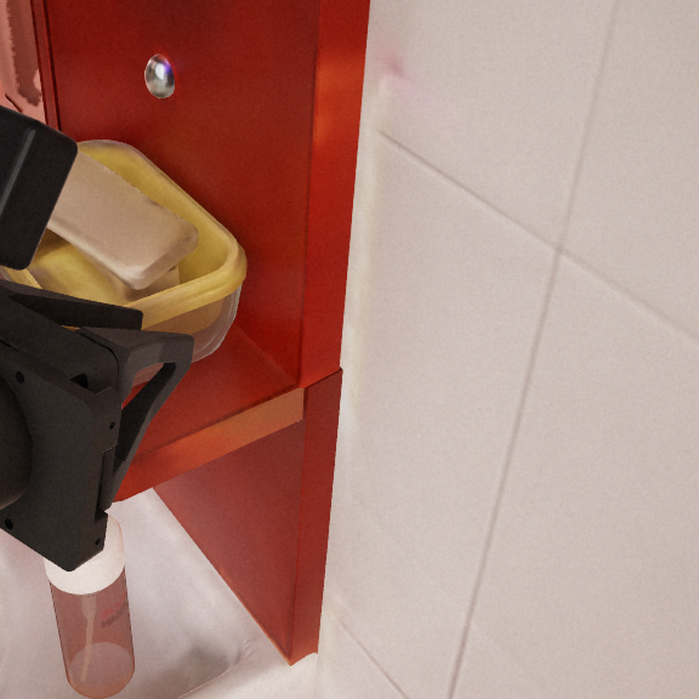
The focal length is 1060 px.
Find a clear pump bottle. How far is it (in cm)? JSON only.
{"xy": [106, 665], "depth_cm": 63.8}
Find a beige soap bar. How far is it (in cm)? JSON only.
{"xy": [94, 197], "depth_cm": 49.3}
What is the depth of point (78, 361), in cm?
33.3
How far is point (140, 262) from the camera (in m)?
0.468
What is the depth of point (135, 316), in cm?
42.7
